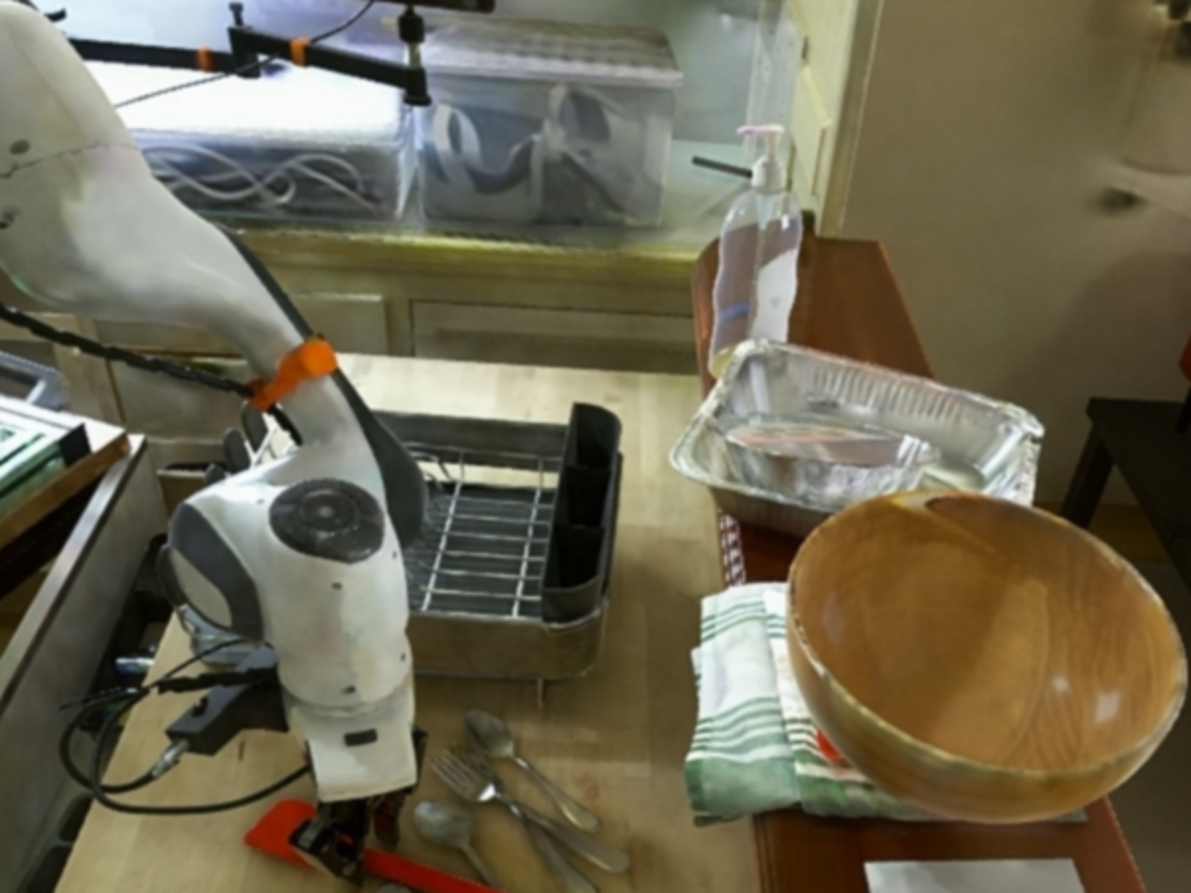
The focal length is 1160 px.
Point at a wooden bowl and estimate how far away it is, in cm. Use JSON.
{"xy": [1033, 621], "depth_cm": 92.2}
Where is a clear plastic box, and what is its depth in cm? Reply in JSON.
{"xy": [528, 161], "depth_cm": 184.4}
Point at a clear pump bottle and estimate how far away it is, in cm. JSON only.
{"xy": [771, 253], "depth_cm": 116.9}
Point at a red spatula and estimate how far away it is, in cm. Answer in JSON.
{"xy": [397, 864], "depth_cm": 93.1}
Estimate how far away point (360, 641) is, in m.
0.732
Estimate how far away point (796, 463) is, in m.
0.987
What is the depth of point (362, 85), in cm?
194.7
